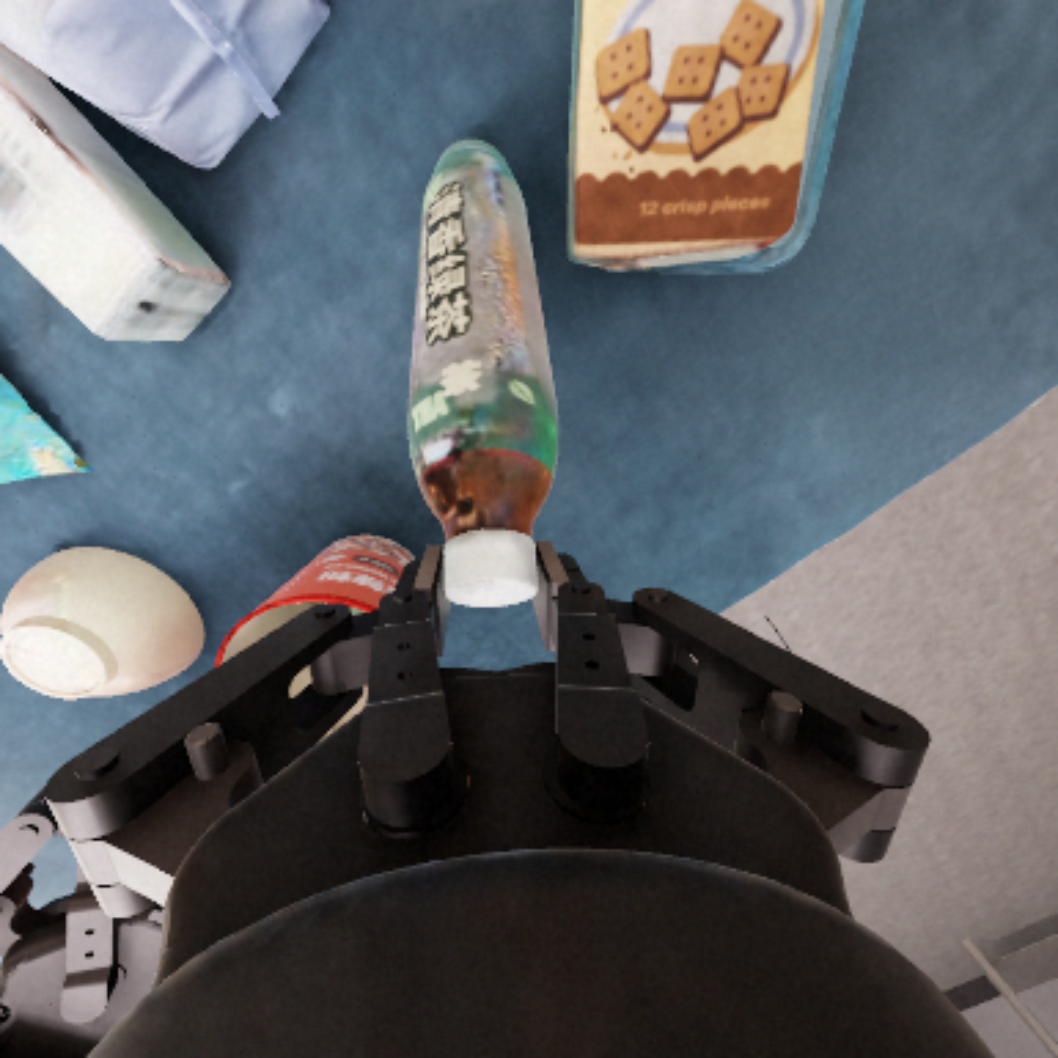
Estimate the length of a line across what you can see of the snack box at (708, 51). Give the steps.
Actual size ≈ 9.4 cm
Edge pixels: (572, 44), (815, 58)
Size in pixels = √((815 − 572)² + (58 − 44)²) = 243 px
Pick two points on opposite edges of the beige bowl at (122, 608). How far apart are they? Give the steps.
Actual size ≈ 9.7 cm
Edge pixels: (101, 550), (101, 694)
Size in pixels = 694 − 550 = 144 px
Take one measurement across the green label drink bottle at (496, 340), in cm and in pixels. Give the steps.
Actual size ≈ 5.0 cm
Edge pixels: (412, 340), (546, 340)
Size in pixels = 546 − 412 = 134 px
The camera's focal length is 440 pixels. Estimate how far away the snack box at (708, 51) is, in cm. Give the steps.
Depth = focal length × actual size / size in pixels = 440 × 9.4 / 243 = 17.0 cm
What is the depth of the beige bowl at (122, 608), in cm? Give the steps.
Depth = focal length × actual size / size in pixels = 440 × 9.7 / 144 = 29.6 cm
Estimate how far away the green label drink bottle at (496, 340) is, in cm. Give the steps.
Depth = focal length × actual size / size in pixels = 440 × 5.0 / 134 = 16.4 cm
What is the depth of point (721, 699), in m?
0.09
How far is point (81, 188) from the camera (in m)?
0.18
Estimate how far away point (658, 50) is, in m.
0.17
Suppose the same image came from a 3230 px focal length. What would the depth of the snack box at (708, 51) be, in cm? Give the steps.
Depth = focal length × actual size / size in pixels = 3230 × 9.4 / 243 = 124.9 cm
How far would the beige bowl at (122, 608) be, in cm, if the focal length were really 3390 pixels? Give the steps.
Depth = focal length × actual size / size in pixels = 3390 × 9.7 / 144 = 228.4 cm
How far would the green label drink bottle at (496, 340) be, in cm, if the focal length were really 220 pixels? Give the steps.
Depth = focal length × actual size / size in pixels = 220 × 5.0 / 134 = 8.2 cm
